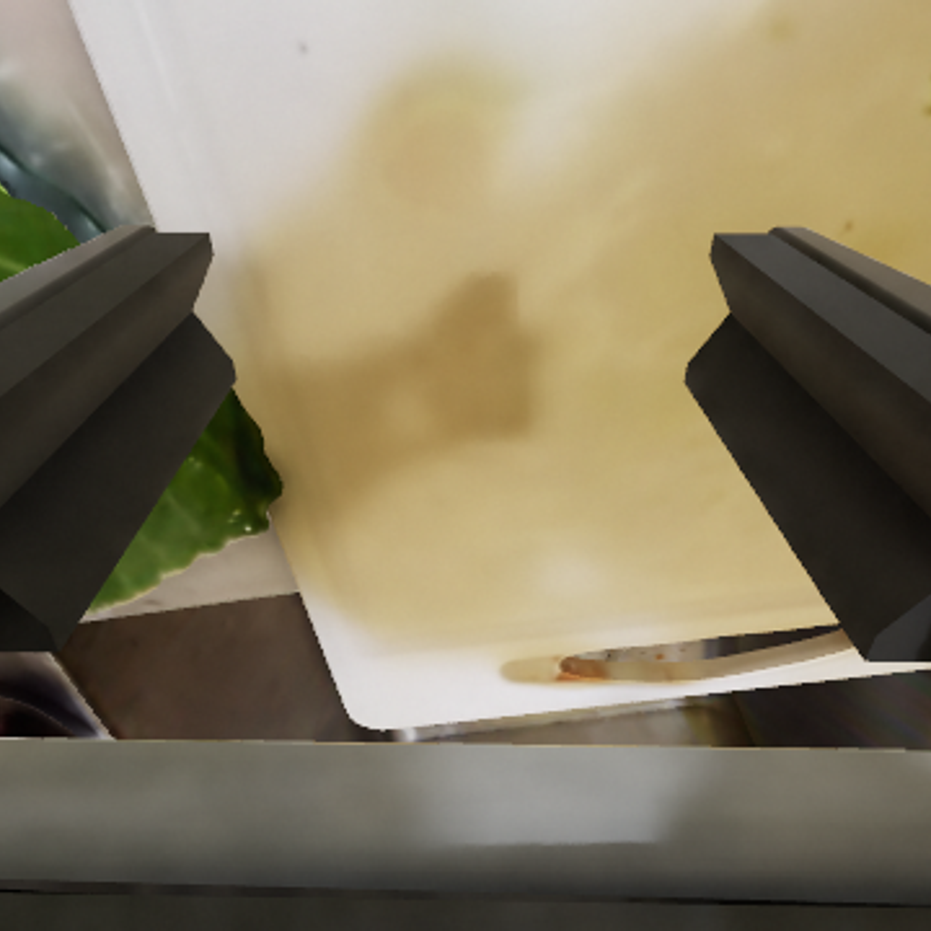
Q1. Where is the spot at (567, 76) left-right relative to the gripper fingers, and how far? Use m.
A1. right by 0.026 m

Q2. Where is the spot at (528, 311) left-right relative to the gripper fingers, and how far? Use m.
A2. right by 0.021 m

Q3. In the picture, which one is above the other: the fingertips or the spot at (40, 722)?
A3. the fingertips

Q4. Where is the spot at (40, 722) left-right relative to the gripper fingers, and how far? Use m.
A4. left by 0.179 m

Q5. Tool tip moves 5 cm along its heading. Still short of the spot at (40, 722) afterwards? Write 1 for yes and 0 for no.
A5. 1

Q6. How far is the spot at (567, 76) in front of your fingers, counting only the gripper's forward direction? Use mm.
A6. about 91 mm

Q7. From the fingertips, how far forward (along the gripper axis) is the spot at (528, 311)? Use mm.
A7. about 92 mm

